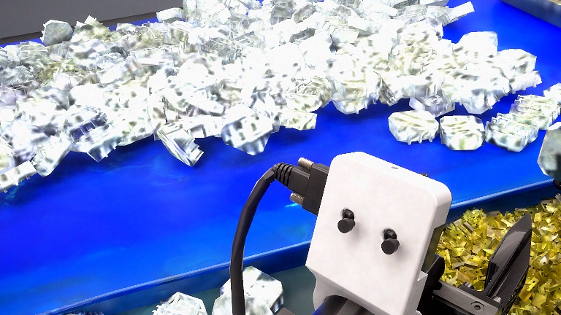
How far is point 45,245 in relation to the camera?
18.50 inches

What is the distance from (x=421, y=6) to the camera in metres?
0.773

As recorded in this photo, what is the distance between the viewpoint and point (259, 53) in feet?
2.150

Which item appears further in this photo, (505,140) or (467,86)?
(467,86)

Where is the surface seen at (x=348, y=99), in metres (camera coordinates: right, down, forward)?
(0.076, -0.066, 0.585)

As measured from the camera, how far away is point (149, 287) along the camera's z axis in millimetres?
420

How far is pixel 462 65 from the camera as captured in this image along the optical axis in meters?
0.611

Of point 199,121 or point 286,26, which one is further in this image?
point 286,26

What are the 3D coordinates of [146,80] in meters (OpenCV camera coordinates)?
(-0.166, -0.095, 0.638)

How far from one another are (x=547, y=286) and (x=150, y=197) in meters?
0.359

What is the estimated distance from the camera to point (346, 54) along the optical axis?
65.8 cm

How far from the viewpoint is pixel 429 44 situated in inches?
24.84

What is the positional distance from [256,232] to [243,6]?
20.96 inches

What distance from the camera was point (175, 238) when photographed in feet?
1.517

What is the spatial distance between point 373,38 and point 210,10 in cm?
34.3

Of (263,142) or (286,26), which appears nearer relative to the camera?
(263,142)

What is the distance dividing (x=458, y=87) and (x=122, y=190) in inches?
14.75
